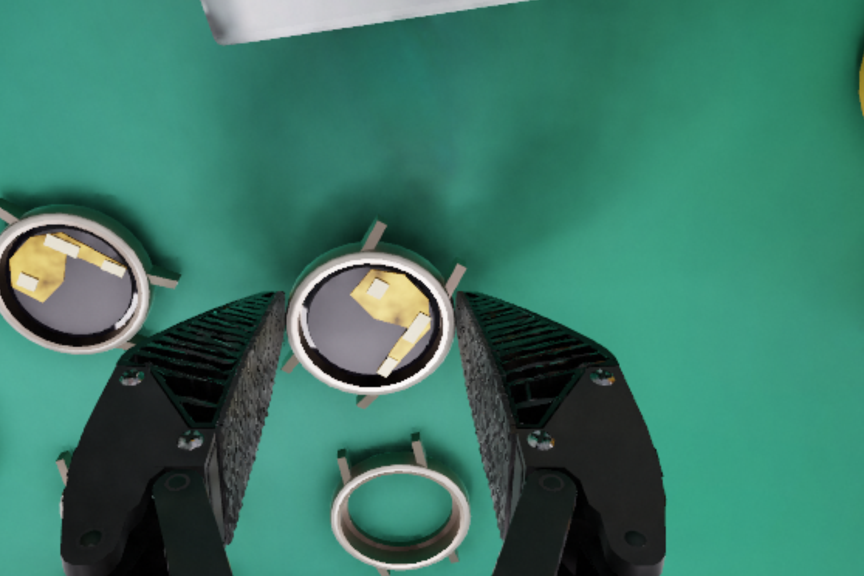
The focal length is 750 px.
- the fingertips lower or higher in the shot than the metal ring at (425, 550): higher
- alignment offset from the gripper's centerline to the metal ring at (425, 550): 1.7 centimetres to the right, 9.7 centimetres down
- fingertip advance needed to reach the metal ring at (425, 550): 0.6 centimetres
